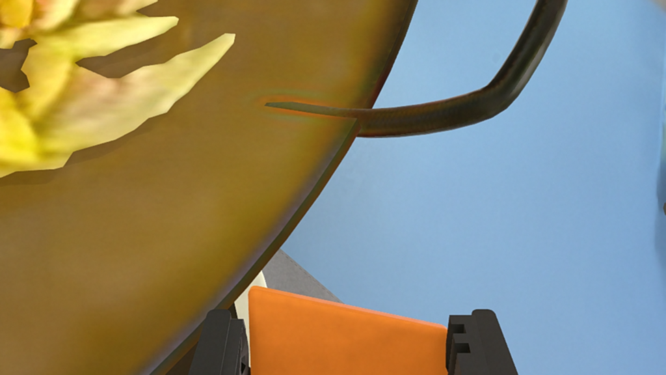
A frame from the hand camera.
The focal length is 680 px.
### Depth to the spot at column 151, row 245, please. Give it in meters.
Approximately 0.173 meters

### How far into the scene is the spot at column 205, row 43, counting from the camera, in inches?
Approximately 9.2 inches

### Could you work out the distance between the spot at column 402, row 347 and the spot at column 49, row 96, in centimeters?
Approximately 16.7 centimeters

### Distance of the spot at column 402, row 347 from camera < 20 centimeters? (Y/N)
Y

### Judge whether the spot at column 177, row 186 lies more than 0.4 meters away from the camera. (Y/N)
N

